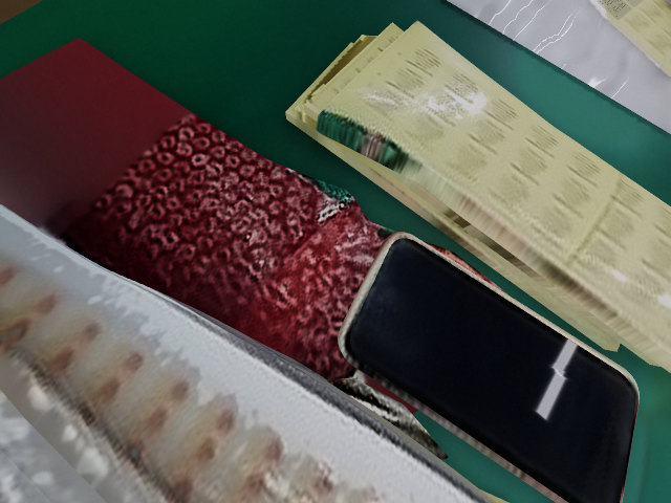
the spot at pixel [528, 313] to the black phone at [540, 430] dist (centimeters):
5.8
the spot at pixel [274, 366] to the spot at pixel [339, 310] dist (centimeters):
4.4
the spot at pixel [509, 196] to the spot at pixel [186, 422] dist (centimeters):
19.1
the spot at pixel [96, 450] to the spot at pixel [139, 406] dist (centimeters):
2.0
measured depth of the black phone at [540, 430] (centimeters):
11.8
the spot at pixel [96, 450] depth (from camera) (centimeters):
9.2
